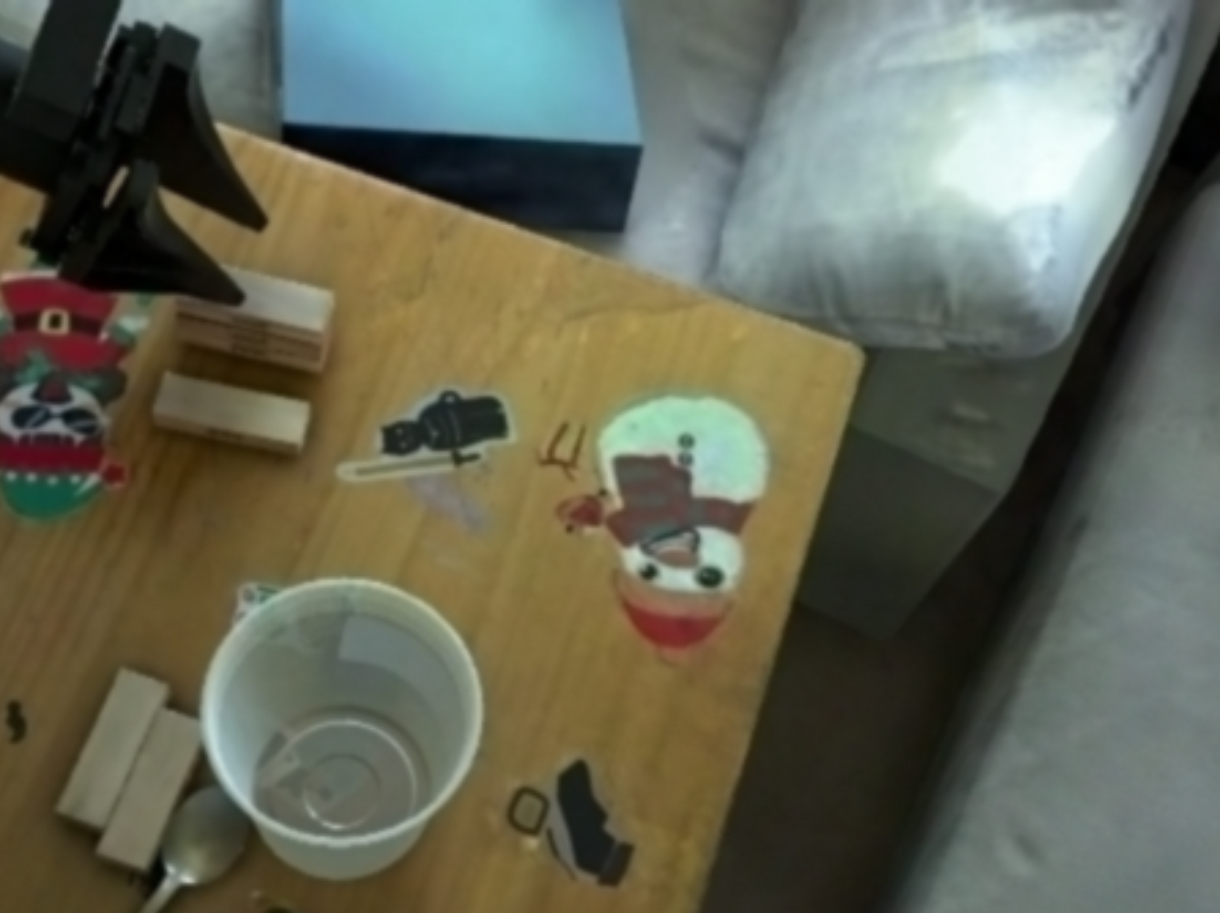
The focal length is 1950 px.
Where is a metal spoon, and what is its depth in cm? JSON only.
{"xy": [206, 851], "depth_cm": 92.2}
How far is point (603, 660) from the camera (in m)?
0.99
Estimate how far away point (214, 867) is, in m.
0.92
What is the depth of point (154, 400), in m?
1.01
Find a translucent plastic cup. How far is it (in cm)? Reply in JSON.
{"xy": [362, 769], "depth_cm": 94.7}
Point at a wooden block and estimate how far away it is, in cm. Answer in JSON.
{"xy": [132, 846], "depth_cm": 90.5}
